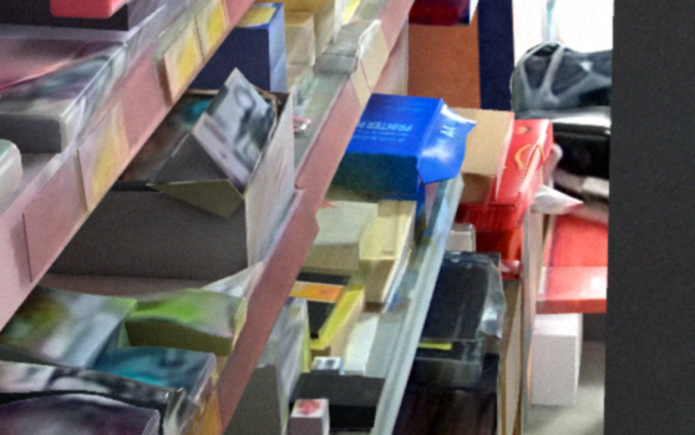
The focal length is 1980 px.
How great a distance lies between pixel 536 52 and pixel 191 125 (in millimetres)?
1774

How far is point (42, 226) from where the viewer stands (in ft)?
3.49

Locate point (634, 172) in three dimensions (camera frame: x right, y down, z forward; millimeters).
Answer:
(316, -49, 2177)

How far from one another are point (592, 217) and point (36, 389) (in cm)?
199.6

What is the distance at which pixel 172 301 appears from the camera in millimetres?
1530

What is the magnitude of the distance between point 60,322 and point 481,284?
4.035ft

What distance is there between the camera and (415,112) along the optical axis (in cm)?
256.2

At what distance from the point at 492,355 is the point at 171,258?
3.117 feet

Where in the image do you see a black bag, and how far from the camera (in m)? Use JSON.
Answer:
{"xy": [537, 71], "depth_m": 3.423}

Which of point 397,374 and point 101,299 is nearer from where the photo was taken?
point 101,299

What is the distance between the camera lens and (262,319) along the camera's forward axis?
1624 mm

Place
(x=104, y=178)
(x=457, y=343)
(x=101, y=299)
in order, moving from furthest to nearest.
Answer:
(x=457, y=343), (x=101, y=299), (x=104, y=178)

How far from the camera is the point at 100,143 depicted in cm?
116.9

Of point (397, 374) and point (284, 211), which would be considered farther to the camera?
point (397, 374)

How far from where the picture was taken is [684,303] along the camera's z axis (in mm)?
2226

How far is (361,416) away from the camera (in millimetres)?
2020

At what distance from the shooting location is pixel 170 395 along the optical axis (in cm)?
136.1

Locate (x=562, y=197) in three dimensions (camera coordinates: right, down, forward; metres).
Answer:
(0.325, -0.030, 2.994)
